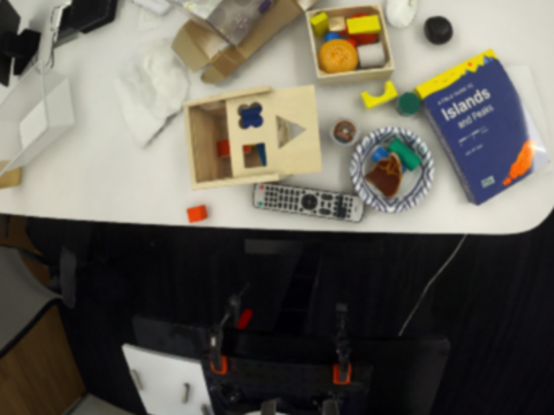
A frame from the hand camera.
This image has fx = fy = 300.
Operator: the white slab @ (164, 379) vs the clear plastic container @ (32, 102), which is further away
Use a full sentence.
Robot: Of the two, the white slab @ (164, 379) and the clear plastic container @ (32, 102), the farther is the clear plastic container.
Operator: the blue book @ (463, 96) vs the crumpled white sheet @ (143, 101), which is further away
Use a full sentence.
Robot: Of the two, the blue book @ (463, 96) and the crumpled white sheet @ (143, 101), the farther is the crumpled white sheet.
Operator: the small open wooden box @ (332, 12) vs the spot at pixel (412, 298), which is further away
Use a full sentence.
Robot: Of the two, the small open wooden box @ (332, 12) and the spot at pixel (412, 298), the farther is the spot at pixel (412, 298).
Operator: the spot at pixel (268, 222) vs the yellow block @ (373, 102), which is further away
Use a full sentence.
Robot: Of the two, the spot at pixel (268, 222) and the yellow block @ (373, 102), the farther is the spot at pixel (268, 222).
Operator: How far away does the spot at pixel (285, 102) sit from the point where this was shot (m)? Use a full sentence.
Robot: Seen from the camera, the spot at pixel (285, 102) lies at a depth of 0.408 meters.
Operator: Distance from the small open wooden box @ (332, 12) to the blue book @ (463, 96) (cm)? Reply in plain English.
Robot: Straight-line distance, the blue book @ (463, 96) to the small open wooden box @ (332, 12): 27.1 centimeters.
